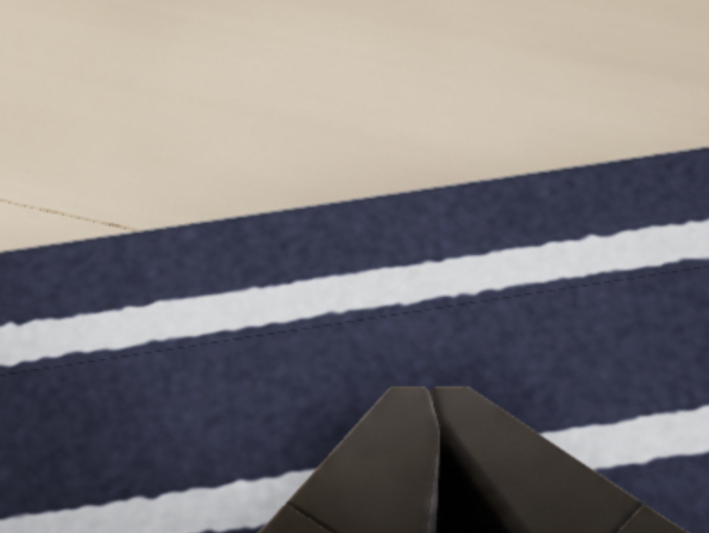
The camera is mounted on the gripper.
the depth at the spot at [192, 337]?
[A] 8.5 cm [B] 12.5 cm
B
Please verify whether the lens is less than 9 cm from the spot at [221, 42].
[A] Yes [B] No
B
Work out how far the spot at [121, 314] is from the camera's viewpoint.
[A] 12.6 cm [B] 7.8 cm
A
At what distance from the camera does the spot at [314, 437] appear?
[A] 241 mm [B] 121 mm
B
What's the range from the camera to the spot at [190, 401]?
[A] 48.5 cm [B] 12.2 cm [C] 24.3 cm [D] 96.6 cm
B
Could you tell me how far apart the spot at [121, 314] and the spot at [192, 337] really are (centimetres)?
0.9 cm.
